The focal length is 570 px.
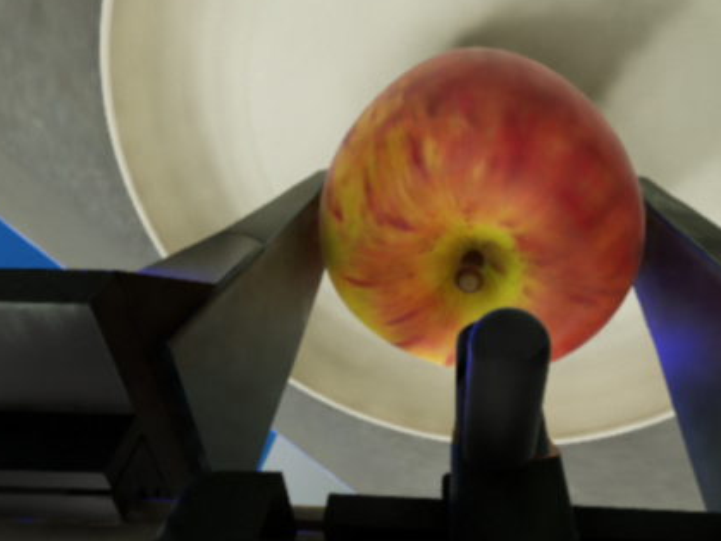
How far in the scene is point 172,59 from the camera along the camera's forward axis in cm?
15.8

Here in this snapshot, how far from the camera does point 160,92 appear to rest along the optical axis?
16.2 cm

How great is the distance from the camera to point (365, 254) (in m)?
0.107

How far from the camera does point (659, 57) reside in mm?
131

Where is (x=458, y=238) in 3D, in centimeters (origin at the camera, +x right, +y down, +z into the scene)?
(2.1, -0.7, 11.0)

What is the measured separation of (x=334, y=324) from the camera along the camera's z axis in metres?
0.201

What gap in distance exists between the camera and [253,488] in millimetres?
48

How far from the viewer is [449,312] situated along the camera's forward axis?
11.6 cm

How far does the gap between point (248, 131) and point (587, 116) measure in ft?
0.350

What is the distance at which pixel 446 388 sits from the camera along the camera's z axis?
199mm

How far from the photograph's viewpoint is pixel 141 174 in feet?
0.548

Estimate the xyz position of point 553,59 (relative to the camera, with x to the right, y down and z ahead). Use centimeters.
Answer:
(5.3, -5.7, 13.8)

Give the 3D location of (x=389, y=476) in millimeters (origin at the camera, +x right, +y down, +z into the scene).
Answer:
(17, 84, 256)
